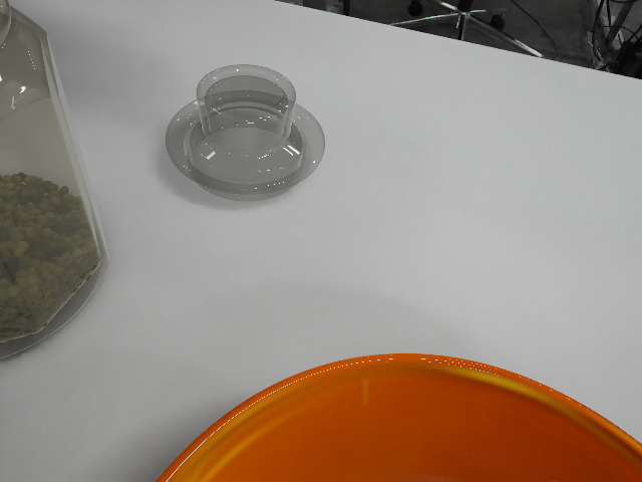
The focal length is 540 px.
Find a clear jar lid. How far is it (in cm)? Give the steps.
Pixel: (243, 108)
Edge pixels: (196, 97), (305, 178)
Size in pixels = √((305 - 196)² + (178 - 97)²) = 136 px
Real size ≈ 7.7 cm
Depth = focal length × real size / size in pixels = 540 × 7.7 / 136 = 30.6 cm
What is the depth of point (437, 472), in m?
0.208
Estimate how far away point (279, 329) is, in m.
0.275
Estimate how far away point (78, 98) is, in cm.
38.5
